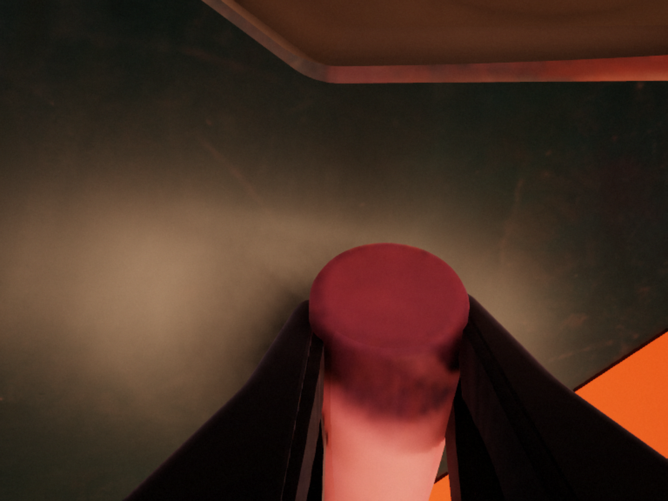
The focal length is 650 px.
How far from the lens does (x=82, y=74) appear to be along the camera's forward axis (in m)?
0.179

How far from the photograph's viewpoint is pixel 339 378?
97 millimetres

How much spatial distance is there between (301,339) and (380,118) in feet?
0.396

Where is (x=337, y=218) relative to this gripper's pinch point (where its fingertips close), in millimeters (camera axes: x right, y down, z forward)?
(-7, -25, 99)

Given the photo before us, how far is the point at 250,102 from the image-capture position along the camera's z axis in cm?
19.1

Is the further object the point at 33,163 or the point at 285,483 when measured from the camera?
the point at 33,163

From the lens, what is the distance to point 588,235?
0.773ft

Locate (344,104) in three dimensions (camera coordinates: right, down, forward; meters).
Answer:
(0.003, -0.044, 0.196)

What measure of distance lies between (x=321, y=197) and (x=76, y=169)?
74 mm

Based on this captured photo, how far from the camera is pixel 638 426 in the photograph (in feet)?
0.949

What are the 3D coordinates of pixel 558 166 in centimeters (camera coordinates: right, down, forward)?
(7.6, -2.8, 22.0)

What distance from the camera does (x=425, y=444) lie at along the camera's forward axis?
0.107 m

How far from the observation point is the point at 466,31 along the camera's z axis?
0.080 feet

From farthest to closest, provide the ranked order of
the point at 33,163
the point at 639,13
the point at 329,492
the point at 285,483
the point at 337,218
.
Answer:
the point at 337,218
the point at 33,163
the point at 329,492
the point at 285,483
the point at 639,13

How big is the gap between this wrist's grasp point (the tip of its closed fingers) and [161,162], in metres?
0.108

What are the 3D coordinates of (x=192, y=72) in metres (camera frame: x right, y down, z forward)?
(-0.040, -0.050, 0.184)

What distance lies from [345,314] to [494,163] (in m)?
0.136

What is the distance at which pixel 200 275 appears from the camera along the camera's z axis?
21.6cm

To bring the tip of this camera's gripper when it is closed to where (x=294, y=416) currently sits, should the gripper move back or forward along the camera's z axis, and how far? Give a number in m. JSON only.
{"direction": "back", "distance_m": 0.043}

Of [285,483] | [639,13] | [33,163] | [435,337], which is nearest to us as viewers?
[639,13]

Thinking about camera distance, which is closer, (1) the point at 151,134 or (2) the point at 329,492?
(2) the point at 329,492

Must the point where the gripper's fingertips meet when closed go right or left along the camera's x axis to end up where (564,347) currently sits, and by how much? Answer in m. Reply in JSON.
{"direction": "right", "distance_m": 0.083}

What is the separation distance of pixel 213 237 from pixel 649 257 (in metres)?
0.162

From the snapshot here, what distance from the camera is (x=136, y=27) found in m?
0.176

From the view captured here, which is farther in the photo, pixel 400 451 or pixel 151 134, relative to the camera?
pixel 151 134

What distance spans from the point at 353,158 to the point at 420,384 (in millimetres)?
121
